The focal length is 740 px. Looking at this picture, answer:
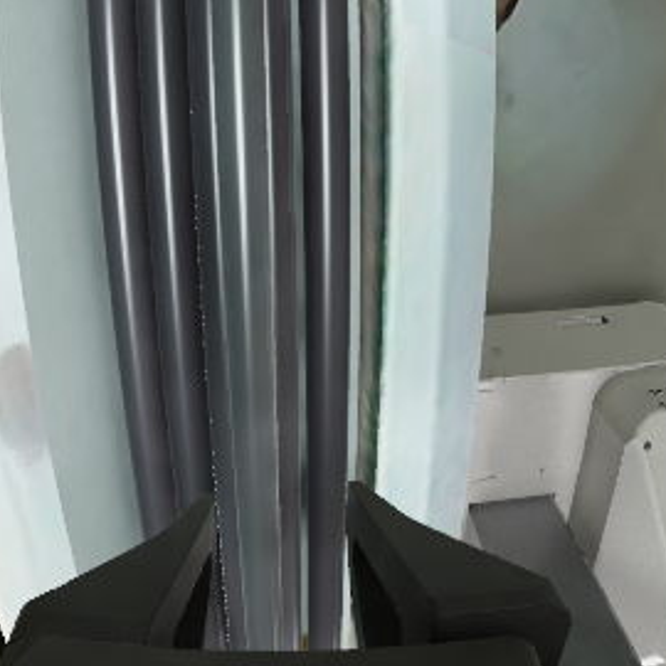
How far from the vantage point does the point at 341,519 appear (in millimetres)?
271

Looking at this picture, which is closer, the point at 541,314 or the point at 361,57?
the point at 361,57

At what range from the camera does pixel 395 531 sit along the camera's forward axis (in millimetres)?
128

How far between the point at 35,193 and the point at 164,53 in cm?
5.6

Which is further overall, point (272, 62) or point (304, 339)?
point (304, 339)

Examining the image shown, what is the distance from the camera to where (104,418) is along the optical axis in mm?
234

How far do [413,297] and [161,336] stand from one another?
81mm

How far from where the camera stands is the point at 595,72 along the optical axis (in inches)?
38.11

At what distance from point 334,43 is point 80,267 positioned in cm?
9.9

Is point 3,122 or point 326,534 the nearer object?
point 3,122

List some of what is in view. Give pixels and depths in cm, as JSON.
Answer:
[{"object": "dark rod", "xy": [242, 240], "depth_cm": 20.7}, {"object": "dark rods", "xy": [134, 242], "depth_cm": 21.8}]

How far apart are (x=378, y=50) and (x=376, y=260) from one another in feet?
0.213

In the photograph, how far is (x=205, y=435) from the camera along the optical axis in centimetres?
25.2

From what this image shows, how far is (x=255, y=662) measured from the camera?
89 millimetres

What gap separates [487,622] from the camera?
3.71 inches

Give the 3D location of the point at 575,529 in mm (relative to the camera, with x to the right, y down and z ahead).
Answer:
(331, 276, 961)

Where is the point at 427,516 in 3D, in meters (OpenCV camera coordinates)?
(0.035, 0.068, 0.266)

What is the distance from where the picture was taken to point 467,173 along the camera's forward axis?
0.212 m
